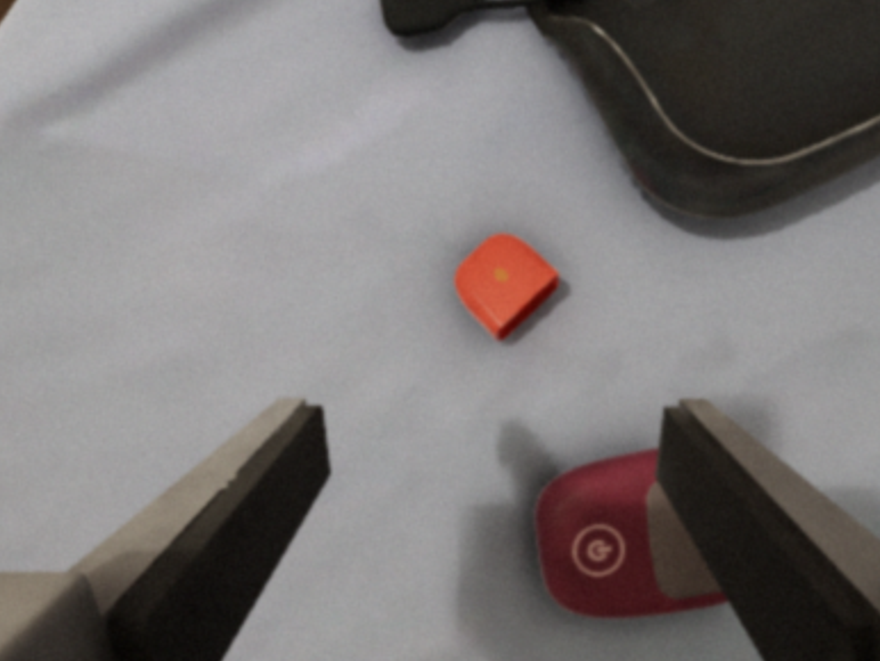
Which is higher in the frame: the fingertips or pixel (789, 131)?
pixel (789, 131)
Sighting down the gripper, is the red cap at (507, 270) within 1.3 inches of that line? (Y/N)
Y
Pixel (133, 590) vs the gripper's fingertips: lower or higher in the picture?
lower
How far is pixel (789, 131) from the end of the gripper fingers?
6.2 inches
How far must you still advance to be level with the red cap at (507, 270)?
3.6 inches
